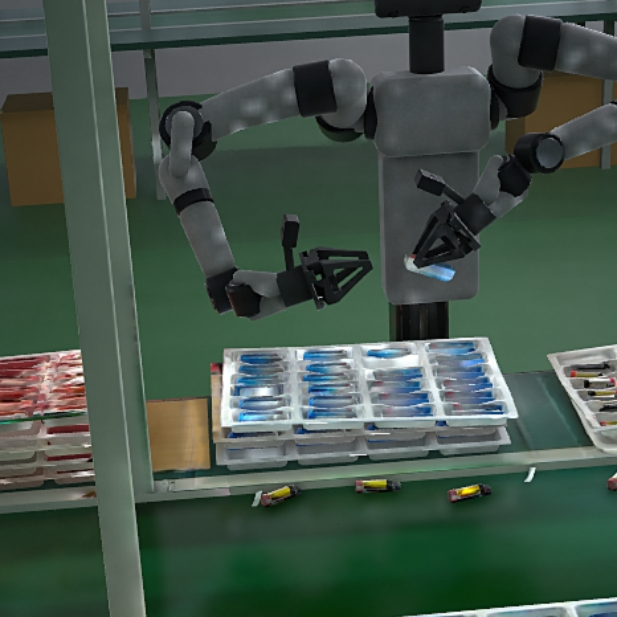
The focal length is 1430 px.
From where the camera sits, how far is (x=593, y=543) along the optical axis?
78.71 inches

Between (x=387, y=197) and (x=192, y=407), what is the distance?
0.496m

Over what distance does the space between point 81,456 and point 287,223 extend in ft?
1.577

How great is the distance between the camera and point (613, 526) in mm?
2041

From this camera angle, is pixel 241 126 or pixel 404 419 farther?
pixel 241 126

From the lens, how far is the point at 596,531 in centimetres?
202.9

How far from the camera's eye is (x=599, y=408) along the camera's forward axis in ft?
7.663

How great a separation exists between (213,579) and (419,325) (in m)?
0.896

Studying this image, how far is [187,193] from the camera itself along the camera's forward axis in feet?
7.562

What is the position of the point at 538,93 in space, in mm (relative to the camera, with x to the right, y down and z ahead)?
(393, -368, 2451)

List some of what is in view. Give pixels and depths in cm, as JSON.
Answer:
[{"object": "white work tray", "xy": [297, 370], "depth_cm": 240.1}]

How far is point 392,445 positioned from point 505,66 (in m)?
0.666

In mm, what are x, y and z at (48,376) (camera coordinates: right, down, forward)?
(-419, 110, 2293)

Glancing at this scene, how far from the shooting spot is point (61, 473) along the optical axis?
2204 millimetres

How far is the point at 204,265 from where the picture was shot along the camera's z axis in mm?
2283

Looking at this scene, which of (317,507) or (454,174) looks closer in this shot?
(317,507)

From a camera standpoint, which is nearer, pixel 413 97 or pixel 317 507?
pixel 317 507

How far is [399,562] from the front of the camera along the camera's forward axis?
1.977 m
